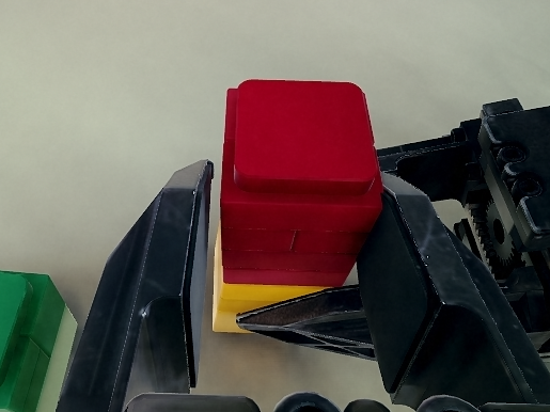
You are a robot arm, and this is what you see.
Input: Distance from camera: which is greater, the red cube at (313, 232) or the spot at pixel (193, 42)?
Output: That would be the spot at pixel (193, 42).
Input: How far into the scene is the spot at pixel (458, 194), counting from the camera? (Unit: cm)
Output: Its depth is about 15.2 cm.
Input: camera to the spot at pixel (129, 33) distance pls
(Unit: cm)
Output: I'd estimate 22.2 cm.
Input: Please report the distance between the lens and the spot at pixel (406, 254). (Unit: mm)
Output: It's 71 mm away.
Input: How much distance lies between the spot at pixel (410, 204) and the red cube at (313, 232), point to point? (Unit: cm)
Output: roughly 2.1 cm
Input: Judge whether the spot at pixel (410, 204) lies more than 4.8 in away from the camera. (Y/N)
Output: N
